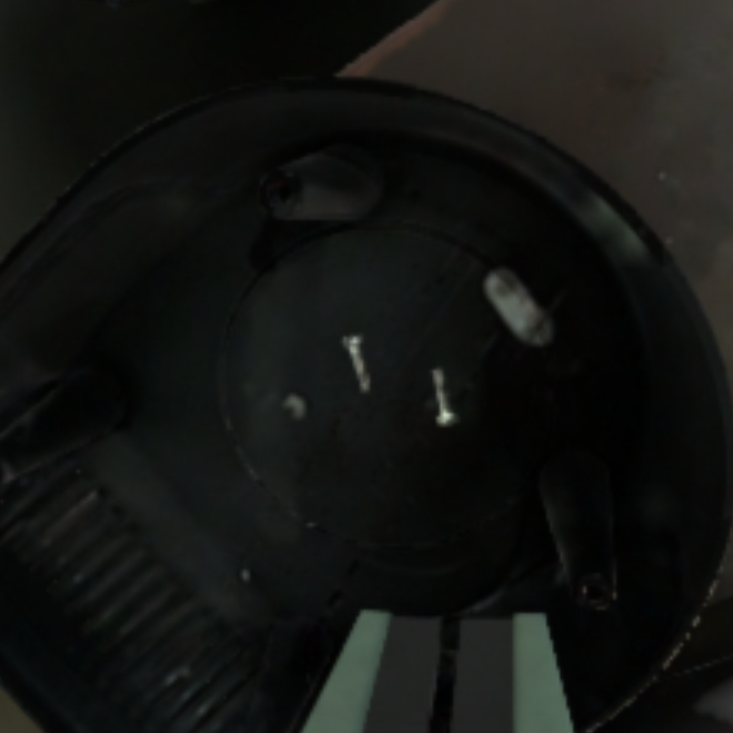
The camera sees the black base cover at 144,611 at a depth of 0.204 m.
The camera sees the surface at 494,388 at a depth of 0.190 m.
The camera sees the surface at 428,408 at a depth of 0.195 m.
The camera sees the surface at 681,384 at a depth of 0.151 m.
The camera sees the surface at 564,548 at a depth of 0.158 m.
